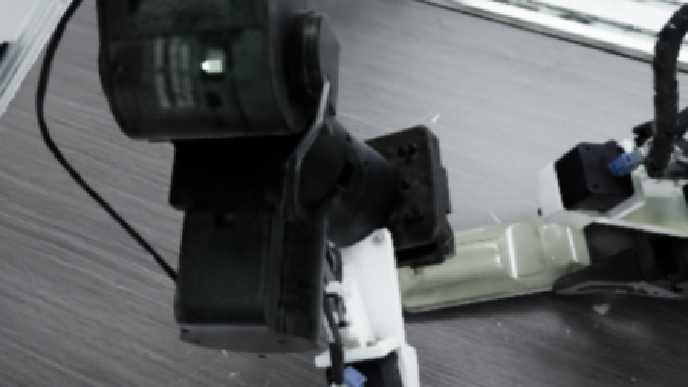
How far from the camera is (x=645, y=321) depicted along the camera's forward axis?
1.987 ft

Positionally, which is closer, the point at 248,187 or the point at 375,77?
the point at 248,187

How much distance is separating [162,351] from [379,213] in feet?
0.901

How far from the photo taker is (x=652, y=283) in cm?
54.1

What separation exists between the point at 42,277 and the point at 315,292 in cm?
39.4

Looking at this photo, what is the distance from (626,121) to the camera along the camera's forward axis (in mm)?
661

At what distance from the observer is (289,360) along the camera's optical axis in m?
0.645

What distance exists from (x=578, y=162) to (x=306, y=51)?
213mm

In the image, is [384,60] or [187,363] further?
[384,60]

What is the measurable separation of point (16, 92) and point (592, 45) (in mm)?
492

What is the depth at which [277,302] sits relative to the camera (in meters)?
0.369

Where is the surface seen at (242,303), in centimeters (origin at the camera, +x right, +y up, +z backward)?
(-3.9, -4.3, -35.3)

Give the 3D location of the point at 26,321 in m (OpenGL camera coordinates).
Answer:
(-0.244, -0.099, -0.699)

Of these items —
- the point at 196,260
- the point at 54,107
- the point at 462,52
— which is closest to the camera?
the point at 196,260

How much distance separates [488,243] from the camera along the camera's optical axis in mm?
616

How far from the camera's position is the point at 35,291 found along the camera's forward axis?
70.7 centimetres

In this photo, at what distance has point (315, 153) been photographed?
40.8 cm

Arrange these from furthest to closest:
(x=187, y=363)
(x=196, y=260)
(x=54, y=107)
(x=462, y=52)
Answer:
(x=54, y=107) > (x=462, y=52) > (x=187, y=363) > (x=196, y=260)

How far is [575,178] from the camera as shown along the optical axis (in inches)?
19.31

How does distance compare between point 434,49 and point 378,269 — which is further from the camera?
point 434,49

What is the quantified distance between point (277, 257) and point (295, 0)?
0.338 feet

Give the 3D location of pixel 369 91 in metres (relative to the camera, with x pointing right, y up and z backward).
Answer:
(0.020, 0.080, -0.713)
